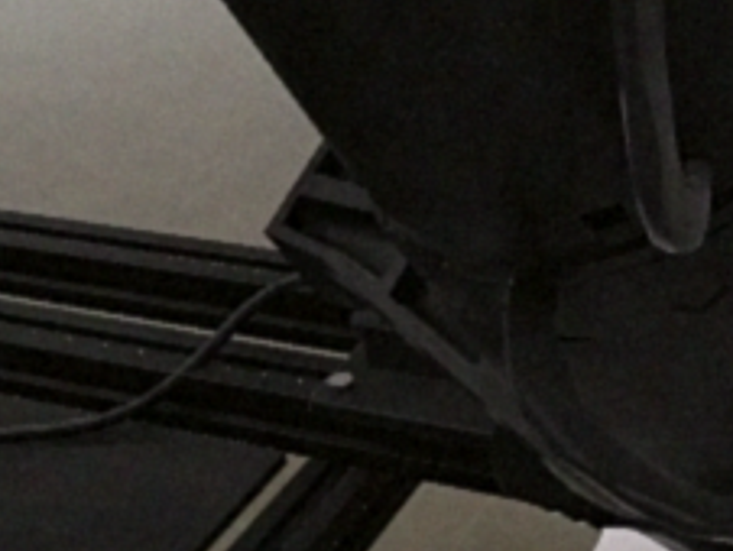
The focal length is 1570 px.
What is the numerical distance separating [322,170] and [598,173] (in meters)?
0.109

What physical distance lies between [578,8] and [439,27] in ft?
0.036

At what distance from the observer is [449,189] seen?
0.144 m

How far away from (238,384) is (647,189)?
1.681 feet

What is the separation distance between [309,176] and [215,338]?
0.392 m

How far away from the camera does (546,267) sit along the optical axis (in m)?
0.150

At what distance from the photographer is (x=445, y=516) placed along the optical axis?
5.739 feet

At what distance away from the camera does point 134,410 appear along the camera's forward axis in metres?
0.634

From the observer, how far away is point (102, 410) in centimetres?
66.5

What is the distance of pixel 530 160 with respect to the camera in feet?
0.449

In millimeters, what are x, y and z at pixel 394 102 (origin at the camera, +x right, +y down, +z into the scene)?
(2, -15, 135)

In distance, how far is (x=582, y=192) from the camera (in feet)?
0.459

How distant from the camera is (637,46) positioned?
0.358 feet

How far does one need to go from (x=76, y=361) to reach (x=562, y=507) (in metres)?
0.465

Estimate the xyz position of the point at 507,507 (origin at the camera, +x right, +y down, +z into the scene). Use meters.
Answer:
(0.158, 0.261, 1.748)

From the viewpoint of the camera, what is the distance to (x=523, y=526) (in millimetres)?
1713

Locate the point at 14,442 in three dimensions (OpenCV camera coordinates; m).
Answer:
(-0.143, 0.068, 0.649)
